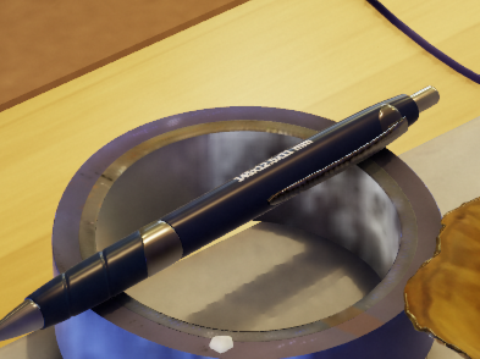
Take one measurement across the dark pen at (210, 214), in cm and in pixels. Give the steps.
Physical size ≈ 1.1 cm
Opposite edges: (200, 196), (222, 236)
Size in pixels = √((222 − 200)² + (236 − 196)²) = 46 px
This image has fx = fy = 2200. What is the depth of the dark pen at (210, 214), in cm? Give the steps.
Depth = focal length × physical size ÷ size in pixels = 2200 × 1.1 ÷ 46 = 52.6 cm
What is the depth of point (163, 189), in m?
0.567
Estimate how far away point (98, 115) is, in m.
1.837
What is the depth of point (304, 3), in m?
1.961
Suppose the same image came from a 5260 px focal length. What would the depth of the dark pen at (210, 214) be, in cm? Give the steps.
Depth = focal length × physical size ÷ size in pixels = 5260 × 1.1 ÷ 46 = 125.8 cm
